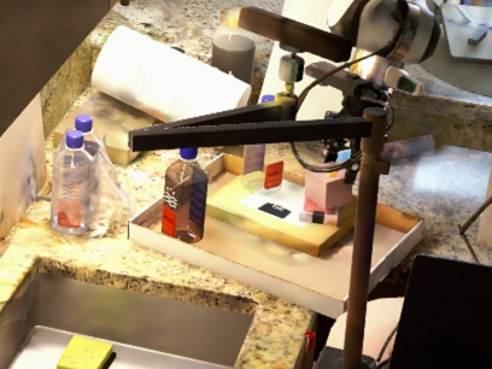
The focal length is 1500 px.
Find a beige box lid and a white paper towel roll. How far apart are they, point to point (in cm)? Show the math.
Beige box lid: at (294, 276), depth ≈ 246.4 cm
White paper towel roll: at (168, 91), depth ≈ 280.1 cm
Offset across the image ≈ 37.1 cm
Depth offset = 280.1 − 246.4 = 33.7 cm
Straight-line distance = √(offset across the image² + depth offset²) = √(37.1² + 33.7²) = 50.1 cm
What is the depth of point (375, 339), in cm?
223.3
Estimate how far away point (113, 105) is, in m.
2.924
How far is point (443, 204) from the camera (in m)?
2.716
